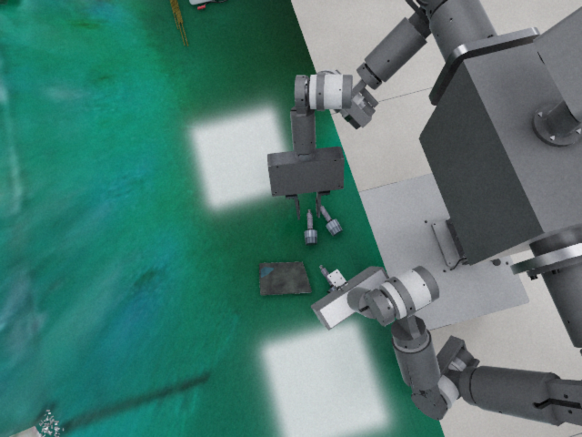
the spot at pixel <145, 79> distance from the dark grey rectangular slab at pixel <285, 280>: 729 millimeters
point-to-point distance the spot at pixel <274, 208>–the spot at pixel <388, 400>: 532 millimeters
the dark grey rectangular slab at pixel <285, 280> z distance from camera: 981 millimeters
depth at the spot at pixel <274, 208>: 1048 millimeters
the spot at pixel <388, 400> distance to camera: 906 millimeters
